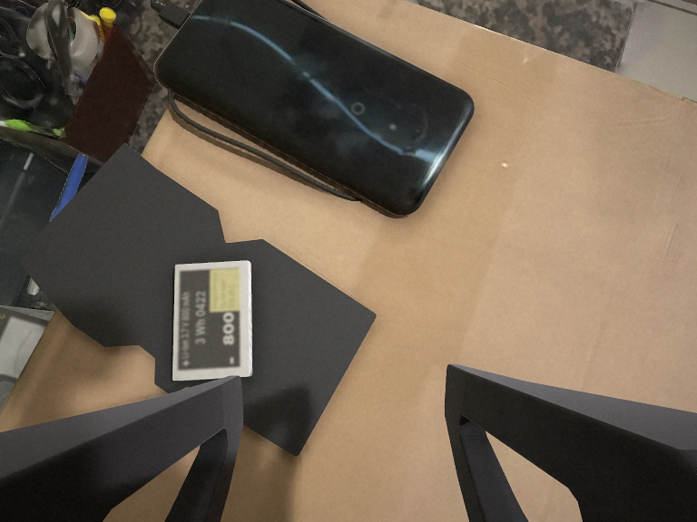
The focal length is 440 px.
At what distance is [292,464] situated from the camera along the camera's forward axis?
187 mm

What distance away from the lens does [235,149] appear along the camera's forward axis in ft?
0.708

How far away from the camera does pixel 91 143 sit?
484 mm

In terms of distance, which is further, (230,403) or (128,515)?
(128,515)

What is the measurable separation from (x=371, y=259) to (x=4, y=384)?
0.397 metres

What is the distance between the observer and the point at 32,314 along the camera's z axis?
427 millimetres

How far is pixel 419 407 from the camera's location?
0.627 feet

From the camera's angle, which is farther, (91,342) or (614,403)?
(91,342)

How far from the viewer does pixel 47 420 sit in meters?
0.192

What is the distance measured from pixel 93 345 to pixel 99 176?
0.263ft

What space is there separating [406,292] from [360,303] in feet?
0.070

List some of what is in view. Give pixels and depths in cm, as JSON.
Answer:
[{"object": "battery", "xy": [202, 304], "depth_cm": 19.3}, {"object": "black phone", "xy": [341, 117], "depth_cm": 20.9}, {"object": "dark grey card", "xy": [120, 211], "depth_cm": 20.8}]

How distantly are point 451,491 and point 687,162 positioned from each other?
189 millimetres

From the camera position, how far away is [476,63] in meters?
0.224

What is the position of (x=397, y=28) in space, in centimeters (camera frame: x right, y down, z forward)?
(2.5, -12.0, 22.8)

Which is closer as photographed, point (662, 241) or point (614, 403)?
point (614, 403)

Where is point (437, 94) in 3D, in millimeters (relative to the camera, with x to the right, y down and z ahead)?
(43, -80, 211)

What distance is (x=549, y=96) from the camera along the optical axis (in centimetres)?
22.0
